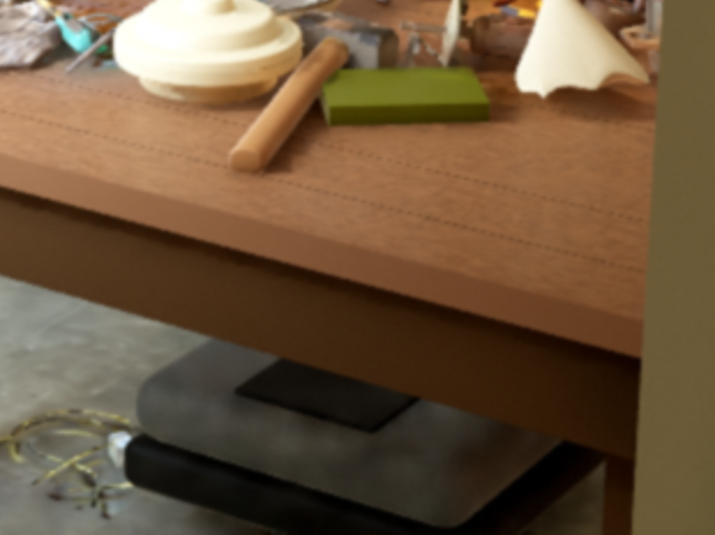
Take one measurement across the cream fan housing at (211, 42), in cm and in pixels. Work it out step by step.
Physical size ≈ 14.0 cm
Edge pixels: (152, 92), (259, 2)
Apparent size = √((259 - 152)² + (92 - 2)²) = 140 px
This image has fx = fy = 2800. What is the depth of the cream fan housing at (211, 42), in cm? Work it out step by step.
Distance = focal length × physical size / apparent size = 2800 × 14.0 / 140 = 280.0 cm
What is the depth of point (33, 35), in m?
2.802
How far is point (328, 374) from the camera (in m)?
3.473
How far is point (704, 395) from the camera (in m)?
1.941
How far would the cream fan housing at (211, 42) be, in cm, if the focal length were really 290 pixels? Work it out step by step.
Distance = focal length × physical size / apparent size = 290 × 14.0 / 140 = 29.0 cm
